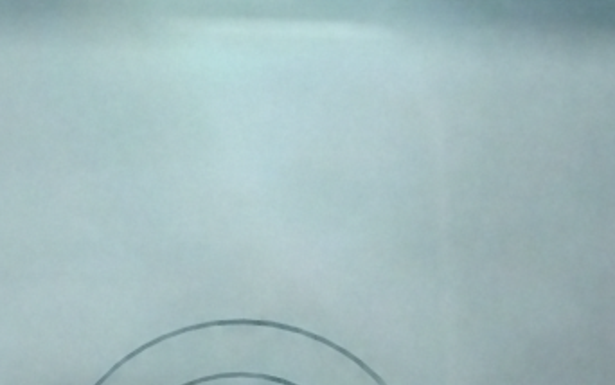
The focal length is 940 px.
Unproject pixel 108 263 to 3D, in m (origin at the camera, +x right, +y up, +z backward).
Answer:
(-0.033, -0.012, -0.152)

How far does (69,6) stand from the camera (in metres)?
0.168

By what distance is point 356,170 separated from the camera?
16.3 cm

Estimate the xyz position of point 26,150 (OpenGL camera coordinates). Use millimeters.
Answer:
(-48, 7, -157)

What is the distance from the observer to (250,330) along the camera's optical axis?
0.152 m

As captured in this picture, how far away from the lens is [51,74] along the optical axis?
163 mm

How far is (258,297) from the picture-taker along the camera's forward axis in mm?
153

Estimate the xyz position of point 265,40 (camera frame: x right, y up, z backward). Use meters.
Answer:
(-0.008, 0.027, -0.170)

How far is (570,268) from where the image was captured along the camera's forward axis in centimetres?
16.1

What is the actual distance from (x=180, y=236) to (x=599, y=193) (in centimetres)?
7.1

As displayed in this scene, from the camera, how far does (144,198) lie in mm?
156

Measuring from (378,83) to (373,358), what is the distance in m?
0.049

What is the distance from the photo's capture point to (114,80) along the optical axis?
0.537 ft

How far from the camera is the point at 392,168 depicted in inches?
6.46
